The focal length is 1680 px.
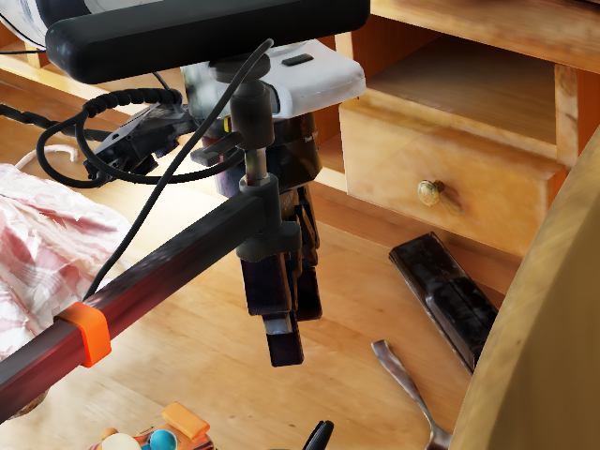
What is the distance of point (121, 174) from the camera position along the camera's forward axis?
1005mm

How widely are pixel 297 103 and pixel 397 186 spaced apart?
30.5 cm

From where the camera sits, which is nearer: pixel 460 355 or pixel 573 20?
pixel 573 20

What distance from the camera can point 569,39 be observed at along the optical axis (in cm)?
107.9

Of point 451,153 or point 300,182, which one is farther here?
point 451,153

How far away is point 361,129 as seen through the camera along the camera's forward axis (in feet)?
4.32

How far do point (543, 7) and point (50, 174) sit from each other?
34.8cm

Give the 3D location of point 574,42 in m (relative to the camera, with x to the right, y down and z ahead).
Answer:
(0.176, -0.117, 1.076)

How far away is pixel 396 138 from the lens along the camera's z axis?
4.242 ft

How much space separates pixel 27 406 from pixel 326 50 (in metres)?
0.49

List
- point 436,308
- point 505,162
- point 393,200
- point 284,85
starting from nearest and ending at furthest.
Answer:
point 284,85
point 505,162
point 393,200
point 436,308

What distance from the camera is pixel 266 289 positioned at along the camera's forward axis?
1.06 m

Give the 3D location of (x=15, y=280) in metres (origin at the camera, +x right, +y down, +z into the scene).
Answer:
(-0.258, 0.051, 1.518)

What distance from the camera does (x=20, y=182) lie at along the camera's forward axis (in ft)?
5.44

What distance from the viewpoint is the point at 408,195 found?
4.309 ft

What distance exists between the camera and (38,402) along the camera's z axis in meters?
1.42

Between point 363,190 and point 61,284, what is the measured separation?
32.4 centimetres

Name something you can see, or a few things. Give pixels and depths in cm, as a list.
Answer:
- curved whitish strand (69, 149): 181.2 cm
- black block (448, 279): 146.7 cm
- metal spoon (443, 440): 132.3 cm
- small drawer (423, 179): 129.3 cm
